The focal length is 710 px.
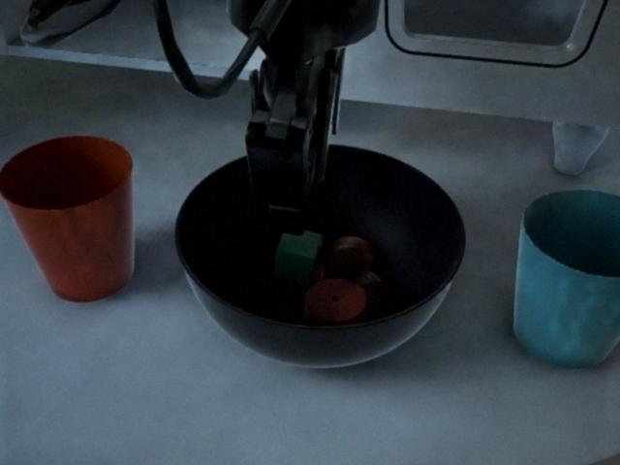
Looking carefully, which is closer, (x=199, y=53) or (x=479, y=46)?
(x=479, y=46)

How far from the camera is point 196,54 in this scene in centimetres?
56.2

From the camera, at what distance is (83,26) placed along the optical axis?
20.2cm

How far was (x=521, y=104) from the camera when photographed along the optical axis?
0.507 m

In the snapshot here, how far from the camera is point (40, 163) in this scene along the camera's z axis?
45.1cm

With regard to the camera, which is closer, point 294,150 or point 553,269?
point 294,150

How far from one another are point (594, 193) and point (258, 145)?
0.688 feet

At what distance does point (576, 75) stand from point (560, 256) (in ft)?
0.433

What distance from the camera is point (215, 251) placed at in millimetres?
461

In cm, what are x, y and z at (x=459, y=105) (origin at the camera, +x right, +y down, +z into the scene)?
(10.8, -9.2, 51.6)

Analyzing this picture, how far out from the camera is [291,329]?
0.356m

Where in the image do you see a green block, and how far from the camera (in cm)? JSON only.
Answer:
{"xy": [303, 252], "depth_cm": 45.3}

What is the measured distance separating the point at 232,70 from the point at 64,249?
8.68 inches

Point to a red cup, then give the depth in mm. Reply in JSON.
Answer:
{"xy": [77, 229], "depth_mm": 408}

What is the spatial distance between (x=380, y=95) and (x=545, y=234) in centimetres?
16.5

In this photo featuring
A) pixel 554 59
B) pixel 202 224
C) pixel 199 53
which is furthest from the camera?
pixel 199 53

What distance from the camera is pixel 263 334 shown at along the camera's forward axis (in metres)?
0.367

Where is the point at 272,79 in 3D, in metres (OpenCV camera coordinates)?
(-0.018, -0.072, 0.336)

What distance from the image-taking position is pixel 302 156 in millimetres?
329
